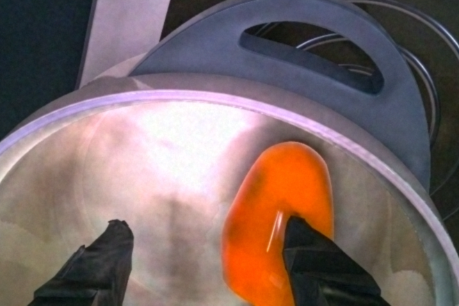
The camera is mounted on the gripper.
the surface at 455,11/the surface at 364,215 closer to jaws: The surface at 364,215
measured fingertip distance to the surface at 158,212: 37 mm
